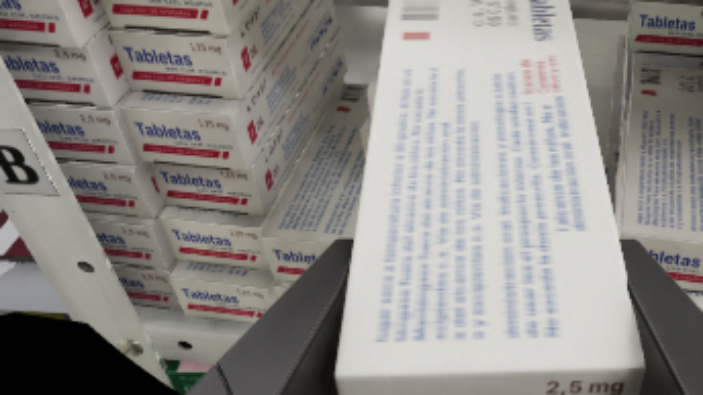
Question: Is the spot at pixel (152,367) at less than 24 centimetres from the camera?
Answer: no

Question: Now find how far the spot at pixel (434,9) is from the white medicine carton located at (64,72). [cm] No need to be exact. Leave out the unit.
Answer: 16

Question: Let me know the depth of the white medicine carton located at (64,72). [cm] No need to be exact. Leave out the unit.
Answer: 28

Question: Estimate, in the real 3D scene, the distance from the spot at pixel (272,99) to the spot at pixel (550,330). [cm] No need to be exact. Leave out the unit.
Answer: 21

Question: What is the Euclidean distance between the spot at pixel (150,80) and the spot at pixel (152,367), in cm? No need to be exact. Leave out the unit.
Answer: 14

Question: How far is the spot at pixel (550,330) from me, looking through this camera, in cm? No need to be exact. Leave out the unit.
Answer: 10

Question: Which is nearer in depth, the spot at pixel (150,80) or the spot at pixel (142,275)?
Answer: spot at pixel (150,80)

